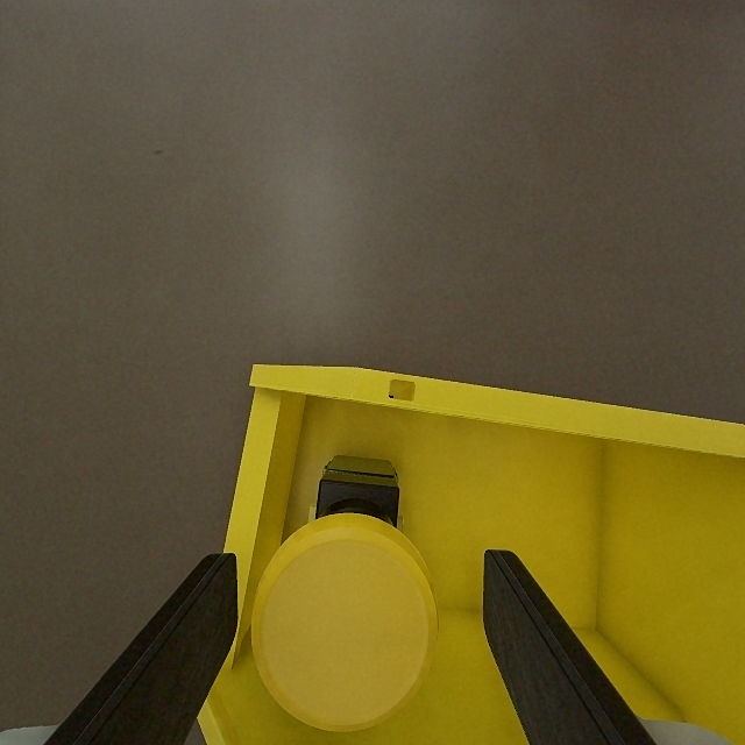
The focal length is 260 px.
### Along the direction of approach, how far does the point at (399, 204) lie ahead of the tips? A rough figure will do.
9 cm.

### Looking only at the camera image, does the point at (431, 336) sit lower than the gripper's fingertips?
No.

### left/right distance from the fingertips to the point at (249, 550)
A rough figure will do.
Left 4 cm.

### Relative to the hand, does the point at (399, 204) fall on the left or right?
Right.

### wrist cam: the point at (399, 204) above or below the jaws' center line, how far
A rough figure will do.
Up 15 cm.

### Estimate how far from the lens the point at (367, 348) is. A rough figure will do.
14 cm.

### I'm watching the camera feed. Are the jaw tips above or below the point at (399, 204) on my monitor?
Below.

